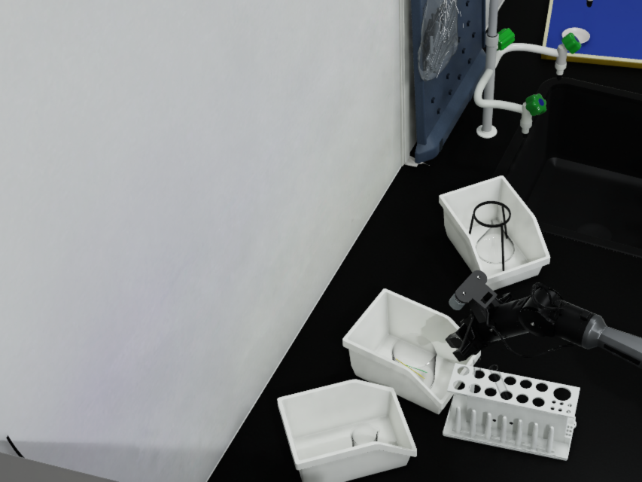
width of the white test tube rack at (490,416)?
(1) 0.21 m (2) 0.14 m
2
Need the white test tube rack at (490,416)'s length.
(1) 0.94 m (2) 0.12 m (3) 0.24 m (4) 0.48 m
3
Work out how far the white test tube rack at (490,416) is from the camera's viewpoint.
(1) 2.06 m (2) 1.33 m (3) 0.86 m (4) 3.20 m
1
